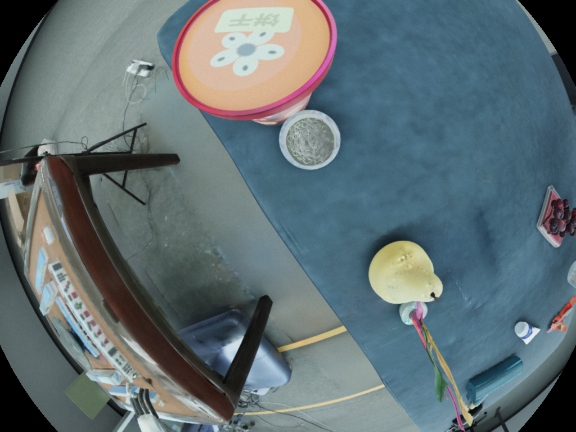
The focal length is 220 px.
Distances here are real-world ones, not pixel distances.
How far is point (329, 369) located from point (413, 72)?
5.377ft

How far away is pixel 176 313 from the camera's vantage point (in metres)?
1.300

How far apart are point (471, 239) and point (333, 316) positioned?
1.044 metres

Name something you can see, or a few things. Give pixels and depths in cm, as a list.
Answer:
- yellow pear (395, 262): 20.7 cm
- colorful decoration (414, 307): 24.8 cm

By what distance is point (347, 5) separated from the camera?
18.9cm

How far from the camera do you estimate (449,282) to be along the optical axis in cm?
25.4

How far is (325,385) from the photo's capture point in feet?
4.231

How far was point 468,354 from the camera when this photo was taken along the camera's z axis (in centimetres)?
27.9

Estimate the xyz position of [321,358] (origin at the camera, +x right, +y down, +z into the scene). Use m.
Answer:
(0.222, 0.942, 1.219)

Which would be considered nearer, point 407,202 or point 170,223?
point 407,202

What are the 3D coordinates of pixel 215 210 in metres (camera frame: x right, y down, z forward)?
(-0.376, -0.028, 1.081)

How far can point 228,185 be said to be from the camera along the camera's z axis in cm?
104.2

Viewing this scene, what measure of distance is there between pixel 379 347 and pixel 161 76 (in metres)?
1.531

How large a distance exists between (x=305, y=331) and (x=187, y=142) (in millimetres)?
1267

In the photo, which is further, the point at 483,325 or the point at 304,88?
the point at 483,325

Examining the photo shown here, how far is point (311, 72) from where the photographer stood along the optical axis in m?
0.114

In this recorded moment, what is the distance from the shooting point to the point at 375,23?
0.628 ft

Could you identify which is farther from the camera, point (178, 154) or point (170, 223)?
point (170, 223)
